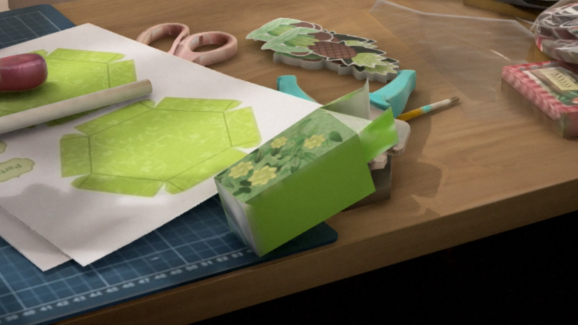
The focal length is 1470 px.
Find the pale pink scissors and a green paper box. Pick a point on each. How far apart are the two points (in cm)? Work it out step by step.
Pale pink scissors: pixel (154, 33), depth ≈ 116.5 cm
Green paper box: pixel (272, 216), depth ≈ 84.1 cm
Offset in the image plane ≈ 15.0 cm
Depth offset = 116.5 - 84.1 = 32.4 cm
Total distance = √(offset in the image plane² + depth offset²) = √(15.0² + 32.4²) = 35.7 cm
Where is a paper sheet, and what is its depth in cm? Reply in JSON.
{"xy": [19, 237], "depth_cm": 88.3}
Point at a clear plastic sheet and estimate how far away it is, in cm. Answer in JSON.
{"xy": [439, 42], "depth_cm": 115.1}
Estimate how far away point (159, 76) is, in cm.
106.1
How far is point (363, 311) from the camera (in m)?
0.972
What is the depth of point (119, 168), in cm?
94.2
